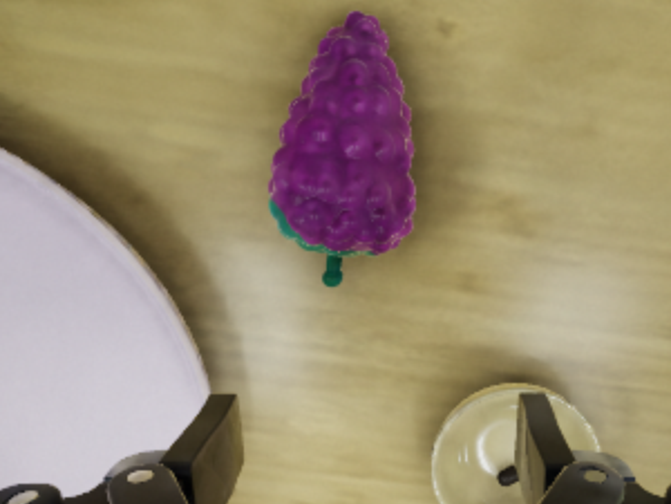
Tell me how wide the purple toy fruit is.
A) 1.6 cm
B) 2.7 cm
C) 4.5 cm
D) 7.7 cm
C
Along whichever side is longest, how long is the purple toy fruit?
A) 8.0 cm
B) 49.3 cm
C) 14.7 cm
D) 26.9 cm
A
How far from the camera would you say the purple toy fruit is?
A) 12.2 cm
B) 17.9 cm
B
